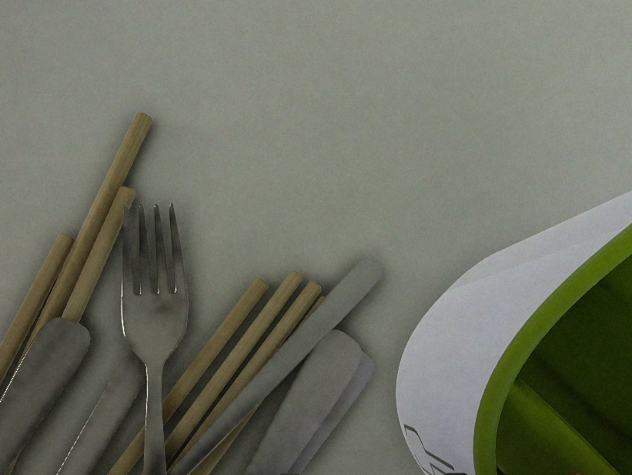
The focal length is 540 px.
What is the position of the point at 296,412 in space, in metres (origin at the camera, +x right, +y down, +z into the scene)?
(-0.007, 0.066, 0.203)

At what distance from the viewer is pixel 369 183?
0.777 ft

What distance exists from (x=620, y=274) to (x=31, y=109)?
22.6cm

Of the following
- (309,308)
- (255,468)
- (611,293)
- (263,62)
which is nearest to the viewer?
(611,293)

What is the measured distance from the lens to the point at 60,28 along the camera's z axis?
0.778 ft

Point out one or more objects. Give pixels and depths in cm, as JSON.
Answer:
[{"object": "chopstick", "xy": [112, 225], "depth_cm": 21.6}, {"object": "silver fork", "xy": [142, 326], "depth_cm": 20.9}]

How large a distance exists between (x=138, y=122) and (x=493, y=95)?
16.1 cm

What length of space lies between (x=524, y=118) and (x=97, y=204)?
0.193 metres

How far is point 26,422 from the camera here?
19.5 cm

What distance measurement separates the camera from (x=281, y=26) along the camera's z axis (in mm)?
248

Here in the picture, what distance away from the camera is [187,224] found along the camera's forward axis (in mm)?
225

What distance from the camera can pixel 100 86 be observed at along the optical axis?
0.234 m

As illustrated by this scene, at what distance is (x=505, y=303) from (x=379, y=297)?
10.5 centimetres

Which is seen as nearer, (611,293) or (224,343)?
(611,293)

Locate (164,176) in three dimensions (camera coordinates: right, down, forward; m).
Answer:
(-0.063, -0.025, 0.228)

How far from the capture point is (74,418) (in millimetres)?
207

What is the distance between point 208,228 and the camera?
0.226m

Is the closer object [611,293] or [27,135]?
[611,293]
